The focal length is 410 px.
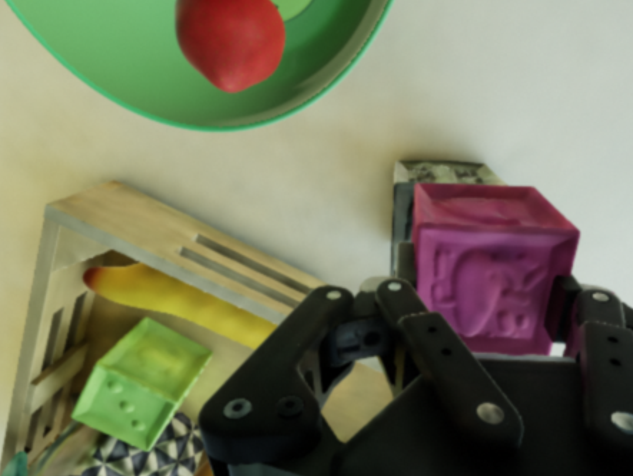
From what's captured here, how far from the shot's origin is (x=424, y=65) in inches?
8.80

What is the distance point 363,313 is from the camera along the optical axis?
12.1cm

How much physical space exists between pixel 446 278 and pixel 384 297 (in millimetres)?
35

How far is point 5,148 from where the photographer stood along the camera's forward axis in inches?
11.57

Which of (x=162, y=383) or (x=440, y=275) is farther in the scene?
(x=162, y=383)

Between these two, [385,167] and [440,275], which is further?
[385,167]

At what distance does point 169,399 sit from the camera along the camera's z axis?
268 mm

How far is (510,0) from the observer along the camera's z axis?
204 millimetres

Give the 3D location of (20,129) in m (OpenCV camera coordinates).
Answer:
(-0.172, -0.062, 0.287)

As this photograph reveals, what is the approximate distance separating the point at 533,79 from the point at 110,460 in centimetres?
35.2

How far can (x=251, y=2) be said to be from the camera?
18.5 cm

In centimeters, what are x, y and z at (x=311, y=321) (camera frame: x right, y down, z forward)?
(0.0, 2.3, 11.0)

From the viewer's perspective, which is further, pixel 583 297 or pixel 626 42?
pixel 626 42

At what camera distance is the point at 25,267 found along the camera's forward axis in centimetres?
32.6

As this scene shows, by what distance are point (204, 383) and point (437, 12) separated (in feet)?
0.981

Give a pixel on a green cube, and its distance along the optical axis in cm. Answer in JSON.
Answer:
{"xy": [165, 369], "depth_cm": 28.9}

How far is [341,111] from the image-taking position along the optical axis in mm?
242

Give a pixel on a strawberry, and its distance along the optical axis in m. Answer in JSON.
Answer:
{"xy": [211, 22], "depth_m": 0.180}

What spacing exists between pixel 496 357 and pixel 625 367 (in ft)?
0.091
